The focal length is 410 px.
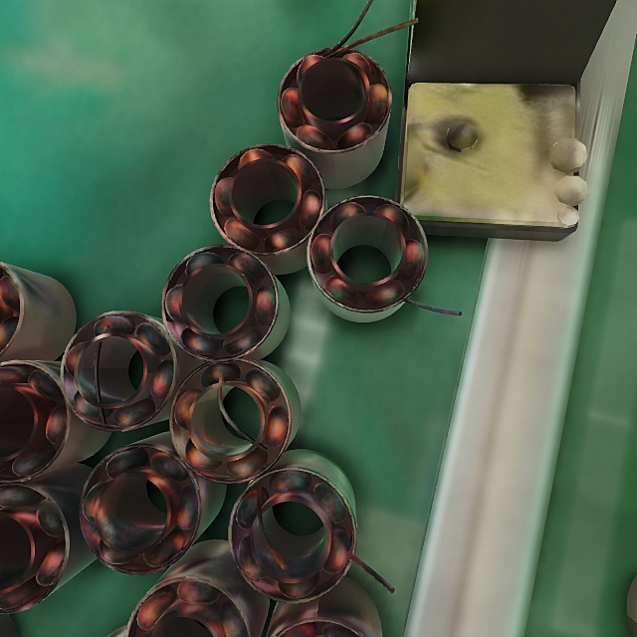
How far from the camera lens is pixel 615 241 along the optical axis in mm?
180

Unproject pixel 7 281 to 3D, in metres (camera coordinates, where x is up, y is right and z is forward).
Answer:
(0.014, -0.120, 0.159)

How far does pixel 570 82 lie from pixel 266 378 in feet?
0.57

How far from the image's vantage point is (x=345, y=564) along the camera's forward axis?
14.2 centimetres

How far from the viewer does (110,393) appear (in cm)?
16.3

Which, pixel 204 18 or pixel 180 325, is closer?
pixel 180 325

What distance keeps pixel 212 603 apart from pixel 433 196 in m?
0.18

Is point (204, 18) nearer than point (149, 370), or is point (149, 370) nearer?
point (149, 370)

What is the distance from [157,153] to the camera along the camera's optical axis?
19.8 cm

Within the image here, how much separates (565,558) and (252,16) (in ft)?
0.93

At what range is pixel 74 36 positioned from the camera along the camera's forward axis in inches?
8.23

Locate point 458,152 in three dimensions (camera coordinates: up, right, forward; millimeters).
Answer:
(70, 59, 173)

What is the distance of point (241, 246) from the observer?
0.532ft

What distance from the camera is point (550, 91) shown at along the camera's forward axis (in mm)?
172

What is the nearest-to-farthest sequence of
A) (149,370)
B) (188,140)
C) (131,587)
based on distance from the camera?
1. (149,370)
2. (131,587)
3. (188,140)

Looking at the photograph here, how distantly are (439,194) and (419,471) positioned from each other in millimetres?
116

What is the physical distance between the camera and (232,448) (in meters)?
0.16
